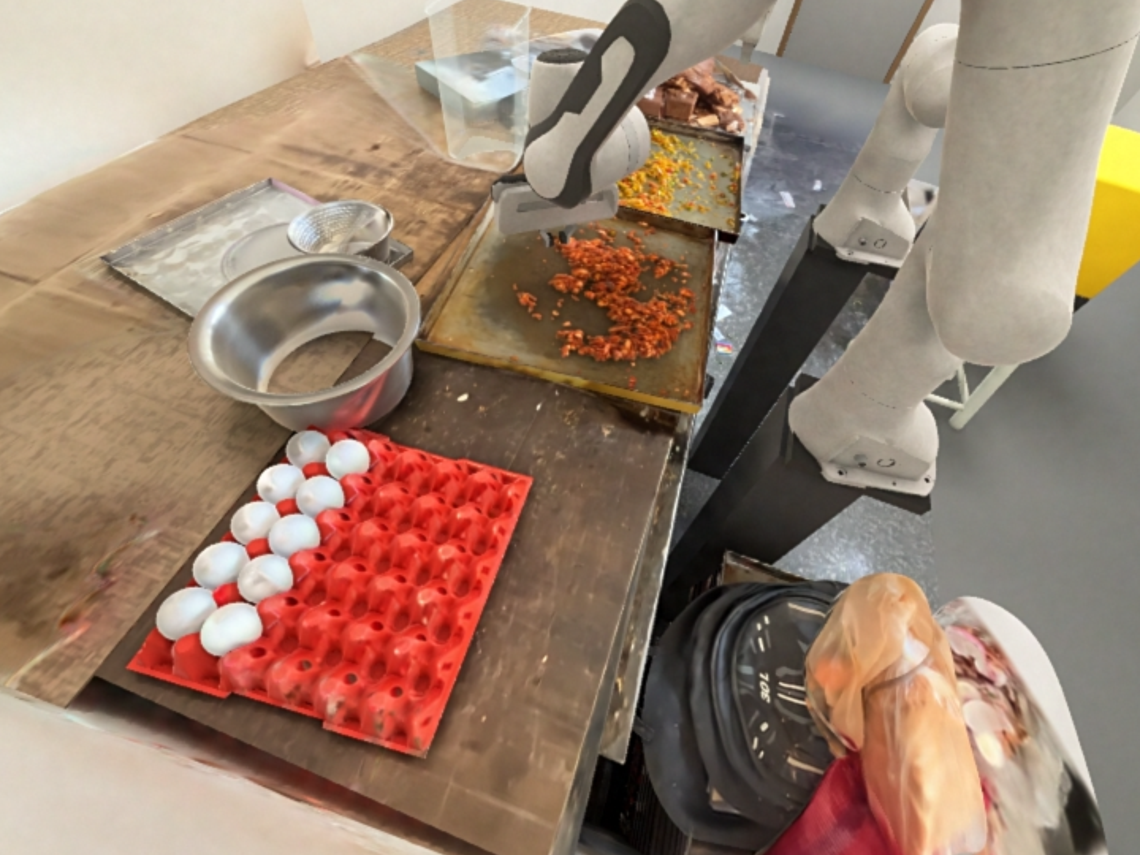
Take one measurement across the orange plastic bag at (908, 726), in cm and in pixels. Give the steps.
True size: about 16.9 cm
Edges: (850, 757), (958, 701)
Size in the image = sqrt((958 - 850)^2 + (757 - 701)^2) = 122 px
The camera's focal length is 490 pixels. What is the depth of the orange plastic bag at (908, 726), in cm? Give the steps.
Distance from the camera = focal length * true size / size in the image = 490 * 16.9 / 122 = 67.9 cm
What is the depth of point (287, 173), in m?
0.980
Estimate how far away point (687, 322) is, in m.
0.861
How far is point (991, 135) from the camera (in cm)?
38.6
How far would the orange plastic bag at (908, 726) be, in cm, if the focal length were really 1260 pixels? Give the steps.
Distance from the camera = focal length * true size / size in the image = 1260 * 16.9 / 122 = 174.5 cm
